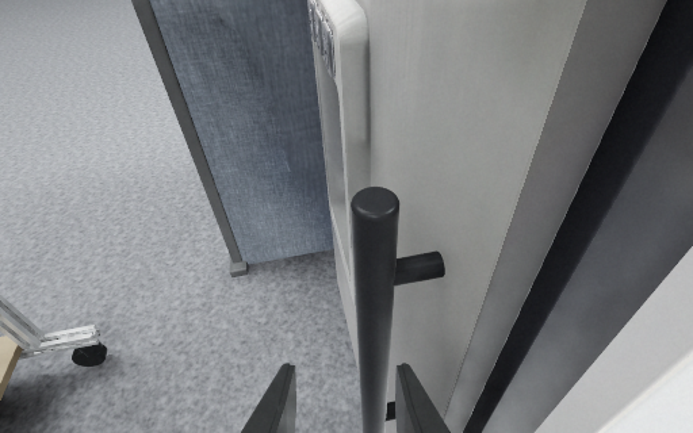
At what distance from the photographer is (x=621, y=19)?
0.049 meters

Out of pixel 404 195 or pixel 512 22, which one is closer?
pixel 512 22

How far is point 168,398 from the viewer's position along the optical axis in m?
0.533

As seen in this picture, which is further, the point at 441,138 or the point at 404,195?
the point at 404,195

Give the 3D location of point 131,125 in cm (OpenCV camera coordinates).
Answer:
(-59.8, -25.5, 108.4)

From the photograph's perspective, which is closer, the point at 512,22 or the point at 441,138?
the point at 512,22

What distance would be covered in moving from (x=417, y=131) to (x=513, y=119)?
0.051m

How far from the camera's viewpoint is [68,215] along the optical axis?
818 millimetres

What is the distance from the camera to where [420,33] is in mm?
100

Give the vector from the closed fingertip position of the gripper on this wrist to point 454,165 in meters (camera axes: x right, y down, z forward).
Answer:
(0.026, -0.051, 0.005)

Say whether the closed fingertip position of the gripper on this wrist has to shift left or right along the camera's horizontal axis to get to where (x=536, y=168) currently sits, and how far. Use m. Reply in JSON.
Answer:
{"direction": "right", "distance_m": 0.032}

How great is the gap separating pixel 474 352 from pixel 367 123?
4.30 inches

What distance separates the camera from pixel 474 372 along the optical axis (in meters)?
0.118

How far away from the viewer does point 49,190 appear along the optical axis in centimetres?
88.6

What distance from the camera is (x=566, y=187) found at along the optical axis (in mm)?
69

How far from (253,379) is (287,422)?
52.1 centimetres

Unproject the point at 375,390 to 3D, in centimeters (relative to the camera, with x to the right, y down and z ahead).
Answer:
(1.2, 6.9, 15.5)

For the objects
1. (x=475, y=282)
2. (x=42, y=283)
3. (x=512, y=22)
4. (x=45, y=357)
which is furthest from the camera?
(x=42, y=283)

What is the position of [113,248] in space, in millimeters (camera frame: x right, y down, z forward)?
(-447, 61, 744)

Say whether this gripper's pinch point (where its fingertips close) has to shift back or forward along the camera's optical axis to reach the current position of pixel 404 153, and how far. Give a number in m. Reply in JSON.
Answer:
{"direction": "forward", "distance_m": 0.044}

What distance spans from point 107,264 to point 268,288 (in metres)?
0.314

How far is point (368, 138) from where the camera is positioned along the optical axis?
0.183m

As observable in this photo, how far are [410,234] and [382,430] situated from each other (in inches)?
4.40

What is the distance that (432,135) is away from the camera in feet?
0.342

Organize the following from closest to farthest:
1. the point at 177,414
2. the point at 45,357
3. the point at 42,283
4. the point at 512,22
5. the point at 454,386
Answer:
the point at 512,22 < the point at 454,386 < the point at 177,414 < the point at 45,357 < the point at 42,283

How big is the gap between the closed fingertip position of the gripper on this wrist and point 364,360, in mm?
54

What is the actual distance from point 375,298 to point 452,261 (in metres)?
0.024
